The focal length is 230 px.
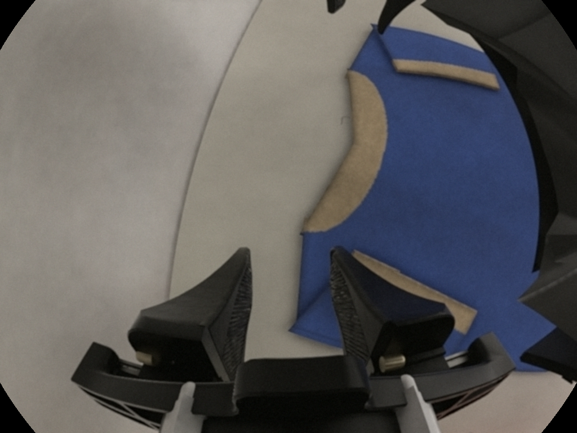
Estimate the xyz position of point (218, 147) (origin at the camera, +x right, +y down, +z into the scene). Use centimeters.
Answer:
(-6.4, -6.4, 20.0)

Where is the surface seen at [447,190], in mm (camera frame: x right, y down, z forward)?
(115, -19, 138)

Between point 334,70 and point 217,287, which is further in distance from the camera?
point 334,70

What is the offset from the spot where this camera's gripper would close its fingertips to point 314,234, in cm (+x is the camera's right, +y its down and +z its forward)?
(1.7, -1.2, 3.9)

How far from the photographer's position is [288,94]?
18.7cm

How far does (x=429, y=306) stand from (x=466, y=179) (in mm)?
135

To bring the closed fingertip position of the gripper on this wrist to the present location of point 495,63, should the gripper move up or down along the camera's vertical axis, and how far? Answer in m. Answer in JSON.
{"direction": "up", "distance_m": 0.035}

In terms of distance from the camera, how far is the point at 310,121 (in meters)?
0.178

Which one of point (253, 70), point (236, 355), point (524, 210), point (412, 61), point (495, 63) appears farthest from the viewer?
point (253, 70)

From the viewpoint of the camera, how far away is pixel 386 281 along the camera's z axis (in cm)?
7.7

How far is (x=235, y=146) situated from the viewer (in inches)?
7.66

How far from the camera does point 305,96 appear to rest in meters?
0.183

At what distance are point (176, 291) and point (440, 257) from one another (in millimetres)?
227

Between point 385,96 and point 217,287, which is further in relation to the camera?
point 385,96

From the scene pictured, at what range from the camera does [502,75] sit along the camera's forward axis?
0.008 meters

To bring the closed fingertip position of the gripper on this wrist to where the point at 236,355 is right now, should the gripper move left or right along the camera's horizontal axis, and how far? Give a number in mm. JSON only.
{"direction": "left", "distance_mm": 21}

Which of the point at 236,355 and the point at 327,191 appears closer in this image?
the point at 236,355

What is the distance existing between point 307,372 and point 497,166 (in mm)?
203

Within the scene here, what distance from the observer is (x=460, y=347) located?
4.70 inches

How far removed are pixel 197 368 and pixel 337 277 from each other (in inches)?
2.69

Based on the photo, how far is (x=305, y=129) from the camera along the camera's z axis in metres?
0.178

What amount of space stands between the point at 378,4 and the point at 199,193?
30.0 centimetres

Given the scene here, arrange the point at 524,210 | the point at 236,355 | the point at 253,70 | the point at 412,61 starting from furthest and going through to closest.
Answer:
the point at 253,70
the point at 412,61
the point at 524,210
the point at 236,355

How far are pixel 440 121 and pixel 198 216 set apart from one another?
8.75 inches

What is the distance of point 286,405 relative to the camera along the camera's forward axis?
0.025 meters

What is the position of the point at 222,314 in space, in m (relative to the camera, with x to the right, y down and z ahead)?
(-0.019, 0.028, 0.061)

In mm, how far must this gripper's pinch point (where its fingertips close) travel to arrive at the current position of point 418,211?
96
